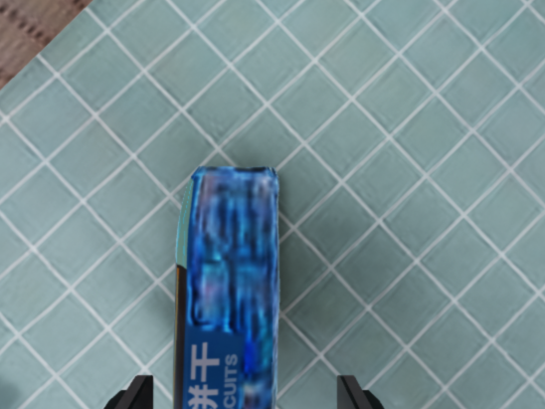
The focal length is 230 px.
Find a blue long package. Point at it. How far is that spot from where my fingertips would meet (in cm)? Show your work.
Where the fingertips would meet: at (245, 383), depth ≈ 11.4 cm
Blue long package: at (238, 383), depth ≈ 12.0 cm
Ahead = object depth − fingertip depth = 12.0 − 11.4 = 0.6 cm
Right of the fingertips ≈ -0.4 cm
Down from the fingertips ≈ 0.5 cm
Distance = √(ahead² + right² + down²) = √(0.6² + (-0.4)² + 0.5²) = 0.9 cm
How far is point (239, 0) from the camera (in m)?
0.168
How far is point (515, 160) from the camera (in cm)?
16.7
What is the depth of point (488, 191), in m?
0.166
